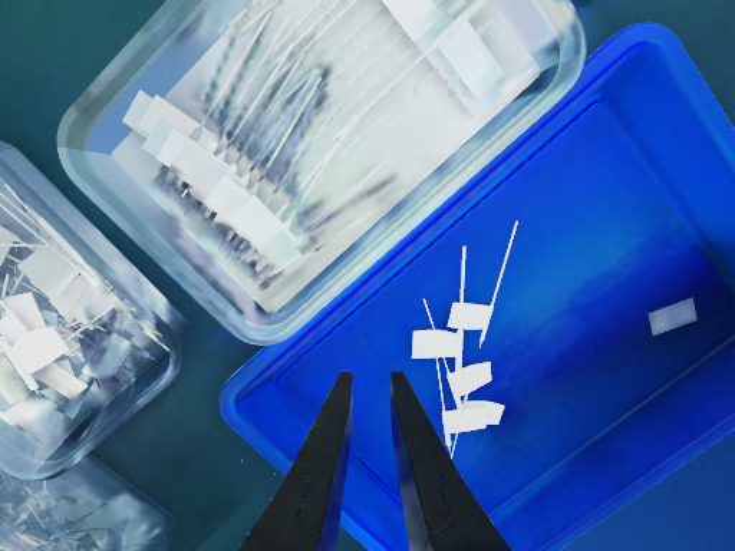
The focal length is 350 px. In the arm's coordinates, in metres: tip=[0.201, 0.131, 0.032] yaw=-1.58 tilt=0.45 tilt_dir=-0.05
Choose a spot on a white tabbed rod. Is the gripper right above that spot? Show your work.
White tabbed rod: at (458, 313)
Where the gripper would land: (366, 303)
Error right in the picture: about 0.055 m
Error up in the picture: about -0.003 m
Picture right, in the arm's axes = (cos(yaw), sin(yaw)) = (cos(-1.58), sin(-1.58)) = (-0.009, -1.000)
Picture up, in the arm's axes = (-sin(yaw), cos(yaw)) = (1.000, -0.009)
Move = error right * picture right + error up * picture up = 0.055 * (-0.009, -1.000) + (-0.003) * (1.000, -0.009) = (-0.003, -0.055) m
New position = tip + move = (0.201, 0.131) + (-0.003, -0.055) = (0.198, 0.076) m
Distance to move = sqrt((-0.003)^2 + (-0.055)^2) = 0.055 m
Lined up (within 0.02 m)? 0.055 >= 0.02, so no
